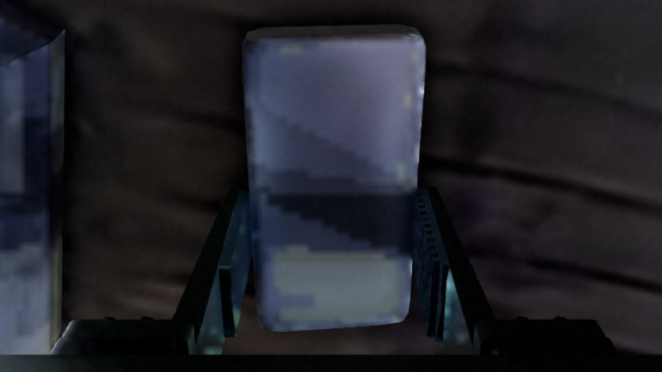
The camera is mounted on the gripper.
### How far from the camera would you say the spot at x=189, y=8 is (cm)? No need to be exact.
20

### Tell me how far into the scene the rounded rectangular block at x=329, y=105 sits, measured from the camera. Answer in cm. No need to be exact.
20

### what depth is the spot at x=338, y=296 at
Answer in cm. No need to be exact.
23

### Where along the depth axis is the spot at x=97, y=344, counting from the camera (cm)? No need to be exact.
13

### Could you estimate how far the spot at x=157, y=151 is from the camera (cm)? No need to be exact.
22

### Which has more distance from the camera: the spot at x=274, y=35 or the spot at x=76, y=126?
spot at x=76, y=126

### What's the distance from my viewpoint to the spot at x=182, y=69 (cm)? No need to be exact.
21

